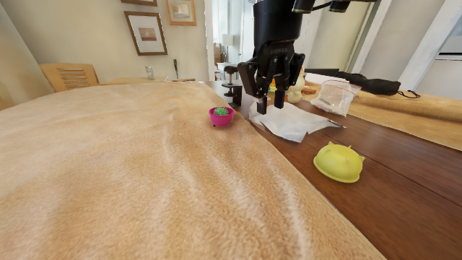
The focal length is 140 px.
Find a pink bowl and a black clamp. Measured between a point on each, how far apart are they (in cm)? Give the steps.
Pink bowl: pixel (215, 120), depth ≈ 30.2 cm
Black clamp: pixel (237, 92), depth ≈ 45.7 cm
Difference in the image plane ≈ 11.7 cm
Depth difference = 45.7 - 30.2 = 15.5 cm
Distance = √(difference in the image plane² + depth difference²) = √(11.7² + 15.5²) = 19.4 cm
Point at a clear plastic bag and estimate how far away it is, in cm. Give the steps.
Pixel: (330, 100)
Edge pixels: (327, 111), (342, 81)
Size in pixels = √((342 - 327)² + (111 - 81)²) = 34 px
Real size ≈ 9.3 cm
Depth = focal length · real size / size in pixels = 140 · 9.3 / 34 = 38.3 cm
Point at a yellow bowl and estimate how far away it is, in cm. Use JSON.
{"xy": [349, 162], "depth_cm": 18.4}
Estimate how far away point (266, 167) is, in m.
0.21
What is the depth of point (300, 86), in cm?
45.5
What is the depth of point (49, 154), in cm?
22.7
